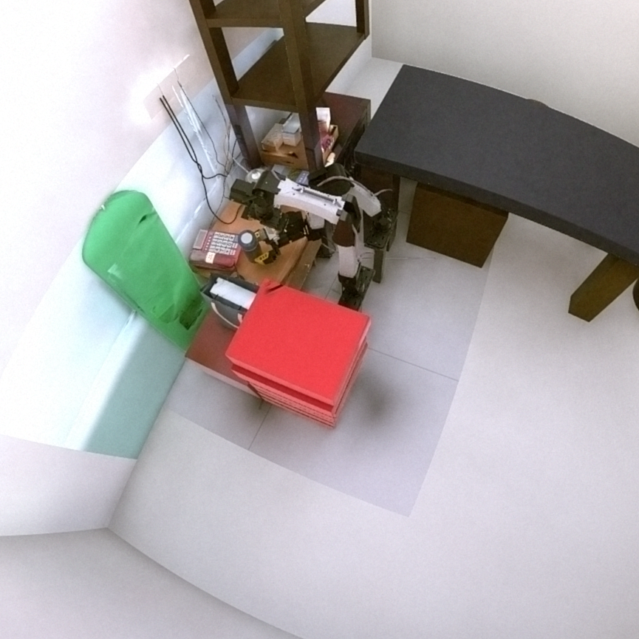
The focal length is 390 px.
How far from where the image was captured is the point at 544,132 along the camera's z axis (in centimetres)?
139.1

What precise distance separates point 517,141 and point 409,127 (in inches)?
18.39

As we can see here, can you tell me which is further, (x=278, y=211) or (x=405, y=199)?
(x=405, y=199)

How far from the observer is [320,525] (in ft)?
4.924

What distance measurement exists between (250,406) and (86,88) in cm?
141.1

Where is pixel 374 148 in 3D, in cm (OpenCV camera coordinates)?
(21.1, -65.7, 139.5)

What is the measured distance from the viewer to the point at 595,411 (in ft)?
5.091

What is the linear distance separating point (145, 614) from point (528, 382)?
6.083 feet

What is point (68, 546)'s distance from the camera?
1.134 metres

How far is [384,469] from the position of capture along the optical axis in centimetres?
157.2

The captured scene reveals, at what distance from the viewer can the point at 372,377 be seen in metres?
1.731

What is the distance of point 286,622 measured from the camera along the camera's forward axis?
4.379 feet

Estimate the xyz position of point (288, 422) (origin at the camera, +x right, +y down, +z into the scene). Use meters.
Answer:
(-0.136, 0.457, 1.685)

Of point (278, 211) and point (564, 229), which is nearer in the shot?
point (278, 211)

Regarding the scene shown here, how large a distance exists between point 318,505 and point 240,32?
196.0cm

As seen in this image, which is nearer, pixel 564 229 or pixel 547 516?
pixel 564 229

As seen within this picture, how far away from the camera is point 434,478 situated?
1.536 metres
